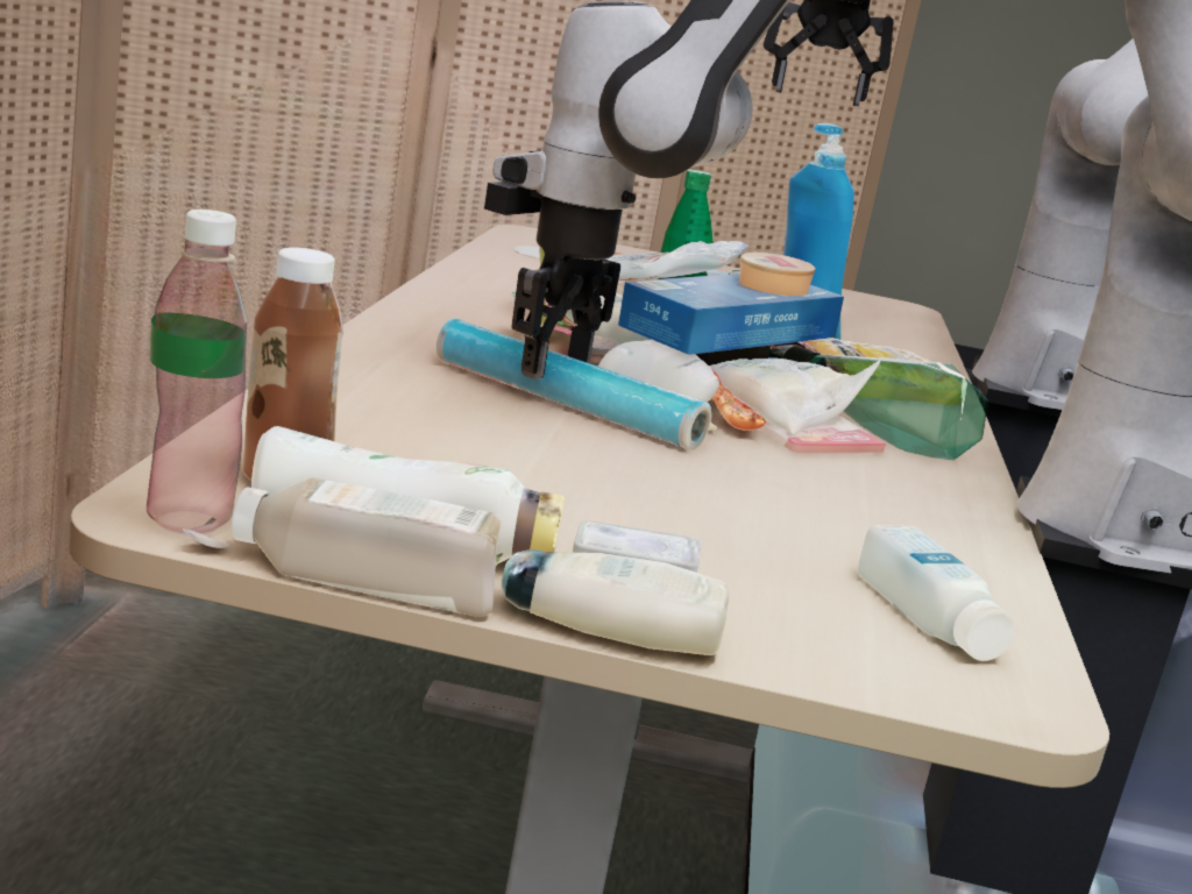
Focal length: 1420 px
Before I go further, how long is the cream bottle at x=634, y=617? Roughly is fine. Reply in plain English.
Around 5 inches, longest side.
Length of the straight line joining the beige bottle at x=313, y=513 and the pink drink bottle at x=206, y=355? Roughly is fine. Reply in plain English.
Best guess: 5 inches.
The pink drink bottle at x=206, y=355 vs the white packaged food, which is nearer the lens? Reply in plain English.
It looks like the pink drink bottle is nearer.
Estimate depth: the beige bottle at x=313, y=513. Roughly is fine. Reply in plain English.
35 inches.
